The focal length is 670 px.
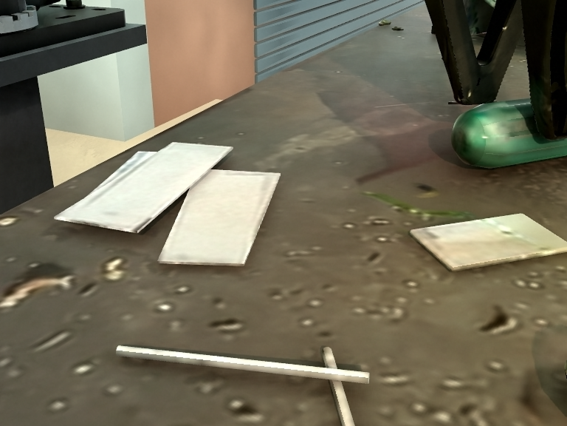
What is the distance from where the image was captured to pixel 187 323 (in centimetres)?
13.2

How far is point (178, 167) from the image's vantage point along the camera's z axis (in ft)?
0.649

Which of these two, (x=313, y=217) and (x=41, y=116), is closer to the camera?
(x=313, y=217)

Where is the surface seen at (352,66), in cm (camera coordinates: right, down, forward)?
(3.6, -7.6, 34.5)

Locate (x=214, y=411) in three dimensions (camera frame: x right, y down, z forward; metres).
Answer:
(-0.011, 0.032, 0.109)

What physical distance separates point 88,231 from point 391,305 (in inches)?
3.14

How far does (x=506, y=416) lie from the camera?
0.108 meters

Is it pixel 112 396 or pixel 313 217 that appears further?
pixel 313 217

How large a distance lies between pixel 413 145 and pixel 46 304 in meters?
0.139

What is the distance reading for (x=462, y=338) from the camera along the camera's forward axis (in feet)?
0.418

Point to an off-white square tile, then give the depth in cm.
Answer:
(503,241), 16.0 cm

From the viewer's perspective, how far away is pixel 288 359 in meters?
0.121

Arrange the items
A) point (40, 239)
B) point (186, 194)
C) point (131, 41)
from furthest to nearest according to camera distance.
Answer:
point (131, 41) → point (186, 194) → point (40, 239)

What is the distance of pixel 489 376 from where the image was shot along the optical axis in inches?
4.60

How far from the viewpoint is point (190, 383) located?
0.378 feet

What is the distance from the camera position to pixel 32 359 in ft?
0.397

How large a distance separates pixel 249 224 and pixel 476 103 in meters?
0.104

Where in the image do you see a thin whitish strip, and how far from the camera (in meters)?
(268, 366), 0.114 meters
